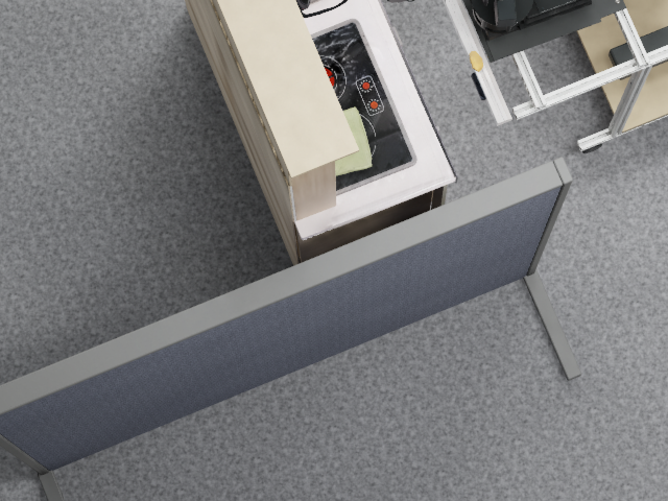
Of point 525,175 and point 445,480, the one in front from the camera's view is point 525,175.
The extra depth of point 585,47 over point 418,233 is 2.9 feet.
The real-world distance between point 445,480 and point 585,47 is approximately 2.9 feet.
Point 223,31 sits 13.0 feet from the camera.
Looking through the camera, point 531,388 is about 15.8 feet away.
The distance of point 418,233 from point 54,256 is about 3.7 feet.
